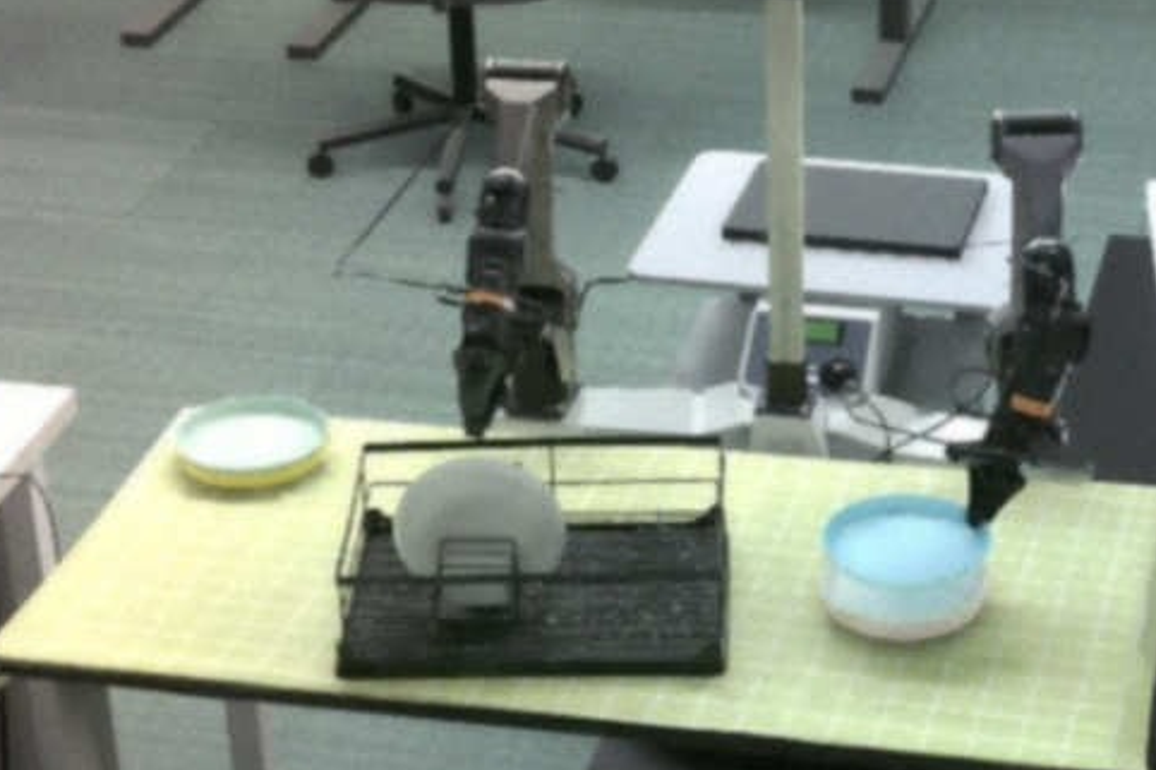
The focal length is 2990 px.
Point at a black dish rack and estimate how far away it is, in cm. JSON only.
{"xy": [696, 574], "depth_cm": 307.8}
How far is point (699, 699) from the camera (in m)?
3.100
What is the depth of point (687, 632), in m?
3.189
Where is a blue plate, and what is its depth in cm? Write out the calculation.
Pixel: (924, 524)
Endpoints: (823, 543), (992, 543)
Size in the image = 992 - 823 = 169 px
True size ≈ 18.3 cm
Distance = focal length * true size / size in the image = 2990 * 18.3 / 169 = 323.8 cm
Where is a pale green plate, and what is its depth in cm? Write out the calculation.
Pixel: (217, 444)
Endpoints: (173, 443), (330, 428)
Size in the image = sqrt((330 - 173)^2 + (443 - 428)^2) = 158 px
True size ≈ 18.5 cm
Distance = focal length * true size / size in the image = 2990 * 18.5 / 158 = 350.1 cm
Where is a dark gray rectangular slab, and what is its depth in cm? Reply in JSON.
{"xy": [852, 205], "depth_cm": 399.0}
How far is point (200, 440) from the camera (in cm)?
357.2
